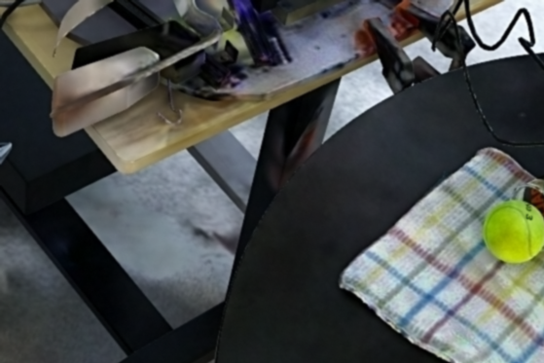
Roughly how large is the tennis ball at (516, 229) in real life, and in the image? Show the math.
True span ≈ 6.6 cm
Edges: (492, 253), (537, 209)
Span in the image = sqrt((537 - 492)^2 + (253 - 209)^2) = 63 px
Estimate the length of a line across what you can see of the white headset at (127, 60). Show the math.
True span ≈ 7.3 cm
Edges: (116, 37), (145, 95)
Span in the image = sqrt((145 - 116)^2 + (95 - 37)^2) = 65 px
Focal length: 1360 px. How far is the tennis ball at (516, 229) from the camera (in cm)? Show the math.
Depth = focal length * true span / span in the image = 1360 * 6.6 / 63 = 142.5 cm
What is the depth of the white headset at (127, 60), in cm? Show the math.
Depth = focal length * true span / span in the image = 1360 * 7.3 / 65 = 152.7 cm
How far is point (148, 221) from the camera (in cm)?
235.7
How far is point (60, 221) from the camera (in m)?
2.207
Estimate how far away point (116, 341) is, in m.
2.115
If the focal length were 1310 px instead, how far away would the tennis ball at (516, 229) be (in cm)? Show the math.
Depth = focal length * true span / span in the image = 1310 * 6.6 / 63 = 137.2 cm
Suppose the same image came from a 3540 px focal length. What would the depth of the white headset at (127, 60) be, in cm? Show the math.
Depth = focal length * true span / span in the image = 3540 * 7.3 / 65 = 397.6 cm
